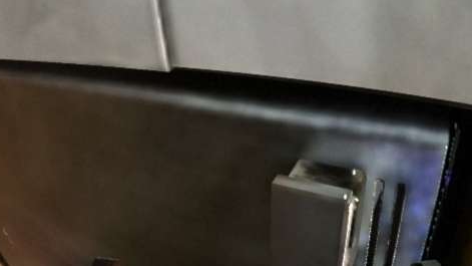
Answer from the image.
**Question:** Relative move from jaws to the surface at (132, 90)? Answer in a sentence.
**Answer:** Travel 0.085m left, 0.008m up and 0.130m forward.

